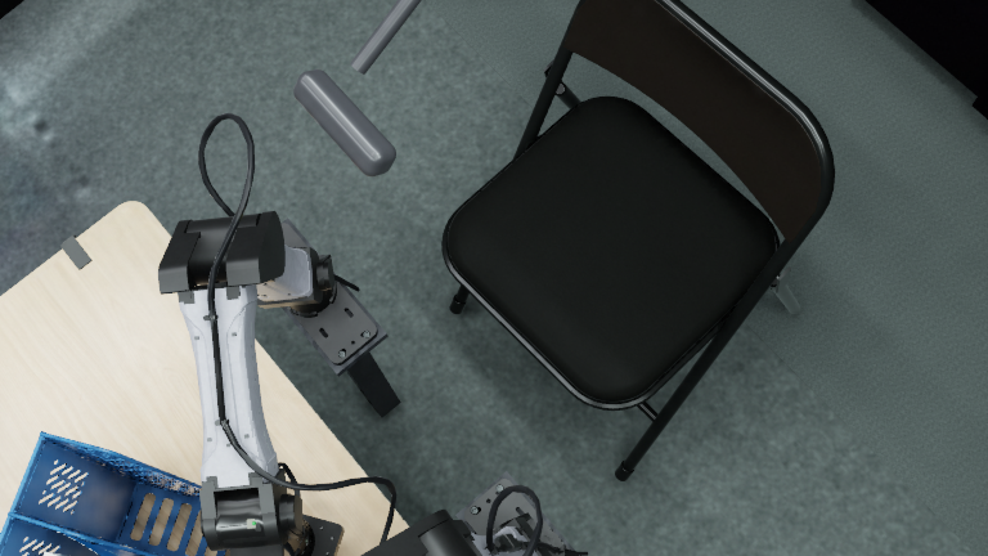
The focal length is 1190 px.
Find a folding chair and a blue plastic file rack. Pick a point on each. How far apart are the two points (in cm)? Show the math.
Folding chair: at (597, 259), depth ≈ 166.6 cm
Blue plastic file rack: at (106, 478), depth ≈ 135.5 cm
Difference in the image plane ≈ 64.2 cm
Depth difference = 166.6 - 135.5 = 31.1 cm
Straight-line distance = √(difference in the image plane² + depth difference²) = √(64.2² + 31.1²) = 71.3 cm
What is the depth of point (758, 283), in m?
1.572
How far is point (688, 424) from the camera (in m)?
2.004
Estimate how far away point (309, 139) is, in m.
2.238
